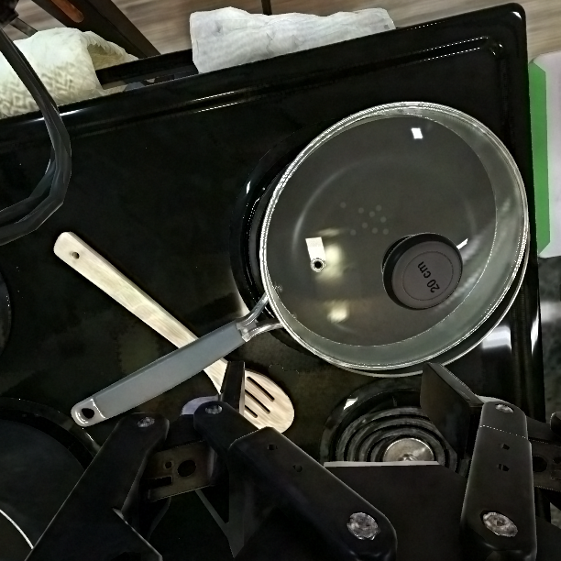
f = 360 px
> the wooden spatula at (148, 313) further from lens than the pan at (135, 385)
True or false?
True.
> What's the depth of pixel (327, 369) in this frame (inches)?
Maybe 14.6 in.
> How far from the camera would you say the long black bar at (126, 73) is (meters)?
That's 0.398 m.
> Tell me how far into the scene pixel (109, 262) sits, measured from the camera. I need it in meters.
Roughly 0.358 m.
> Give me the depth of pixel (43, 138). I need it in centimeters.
That's 33.7 cm.
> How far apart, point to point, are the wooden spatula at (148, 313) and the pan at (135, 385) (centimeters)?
They're about 9.9 cm apart.
